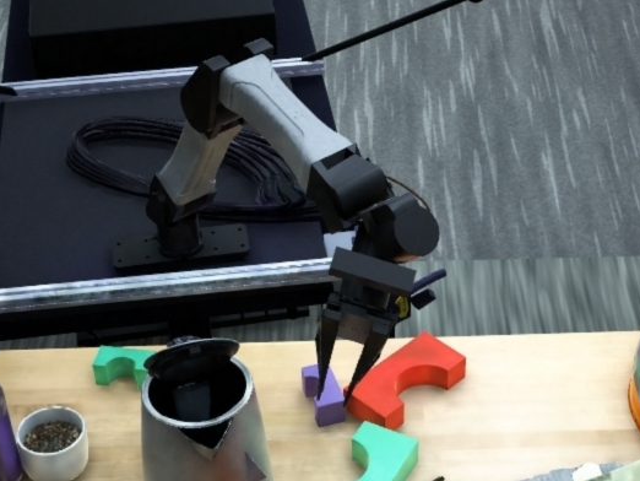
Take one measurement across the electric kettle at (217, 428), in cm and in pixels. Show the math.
True size ≈ 13.0 cm
Edge pixels: (141, 432), (263, 426)
Apparent size = √((263 − 141)² + (432 − 426)²) = 122 px
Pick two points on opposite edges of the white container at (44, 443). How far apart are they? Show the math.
True size ≈ 7.9 cm
Edge pixels: (19, 453), (86, 437)
Apparent size = √((86 − 19)² + (453 − 437)²) = 69 px
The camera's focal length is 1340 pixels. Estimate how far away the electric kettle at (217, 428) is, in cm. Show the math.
Depth = focal length × true size ÷ apparent size = 1340 × 13.0 ÷ 122 = 142.8 cm
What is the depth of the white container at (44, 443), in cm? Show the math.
Depth = focal length × true size ÷ apparent size = 1340 × 7.9 ÷ 69 = 153.4 cm
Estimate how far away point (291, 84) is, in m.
2.413
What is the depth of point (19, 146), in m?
2.233
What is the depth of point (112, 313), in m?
1.924
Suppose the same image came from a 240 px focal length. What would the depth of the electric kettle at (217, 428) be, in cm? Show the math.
Depth = focal length × true size ÷ apparent size = 240 × 13.0 ÷ 122 = 25.6 cm
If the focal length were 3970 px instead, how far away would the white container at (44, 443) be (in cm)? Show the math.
Depth = focal length × true size ÷ apparent size = 3970 × 7.9 ÷ 69 = 454.5 cm
